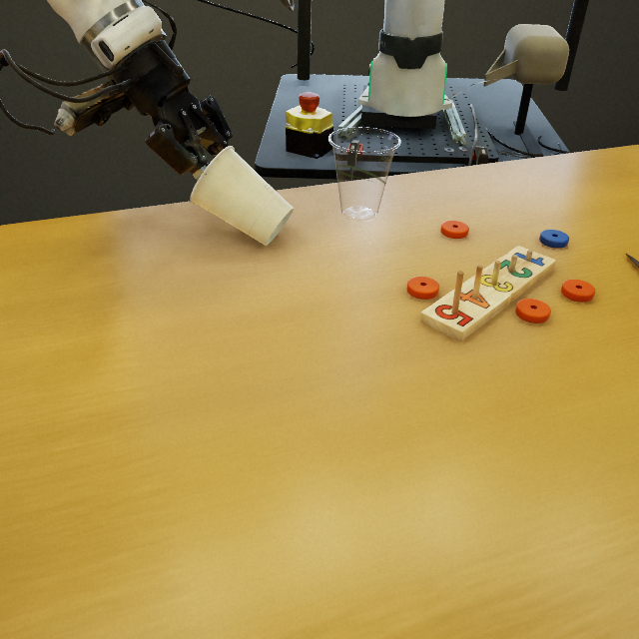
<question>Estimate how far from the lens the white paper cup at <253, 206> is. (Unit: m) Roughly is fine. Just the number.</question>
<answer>0.80</answer>
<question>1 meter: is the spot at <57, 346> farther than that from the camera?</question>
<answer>no</answer>
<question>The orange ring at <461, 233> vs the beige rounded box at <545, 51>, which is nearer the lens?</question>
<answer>orange ring</answer>
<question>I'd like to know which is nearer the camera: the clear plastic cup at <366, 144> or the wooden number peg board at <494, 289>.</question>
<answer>wooden number peg board</answer>
